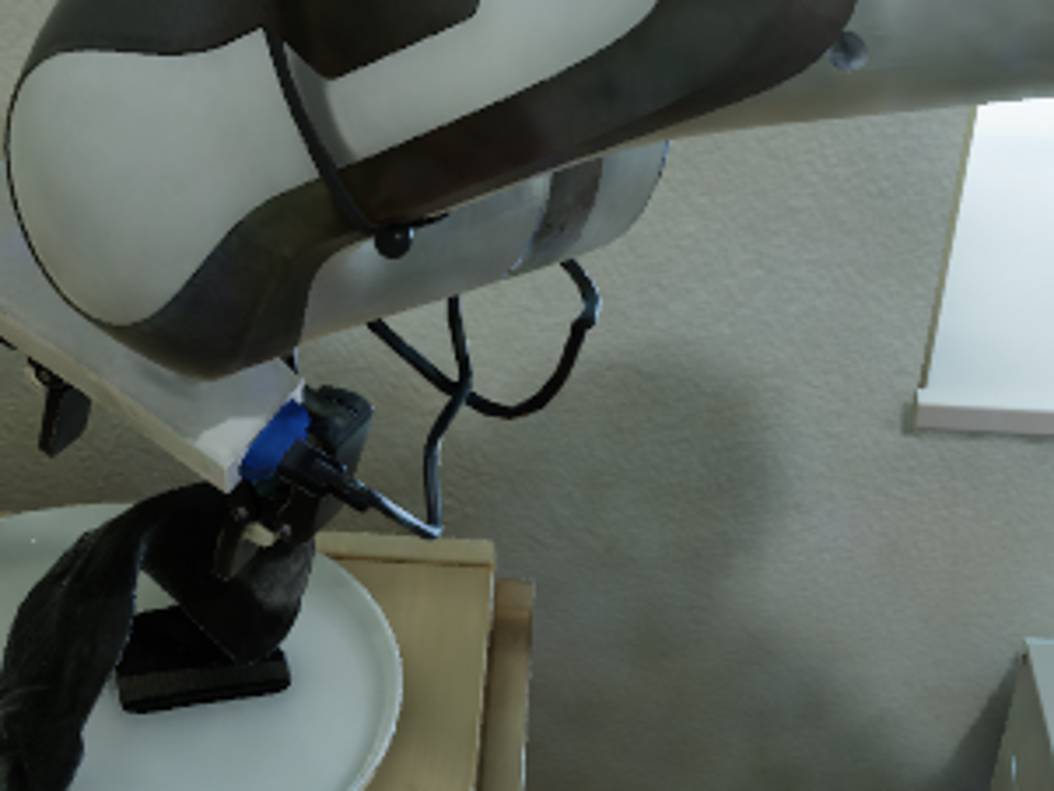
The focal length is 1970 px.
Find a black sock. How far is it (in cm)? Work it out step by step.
Pixel: (197, 652)
Edges: (72, 546), (156, 713)
Size in pixels = √((156 - 72)² + (713 - 546)²) = 187 px
Actual size ≈ 8.4 cm
Depth = focal length × actual size / size in pixels = 1970 × 8.4 / 187 = 88.5 cm
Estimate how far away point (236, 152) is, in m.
0.432
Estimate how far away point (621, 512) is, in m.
1.093
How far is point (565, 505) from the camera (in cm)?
108.9
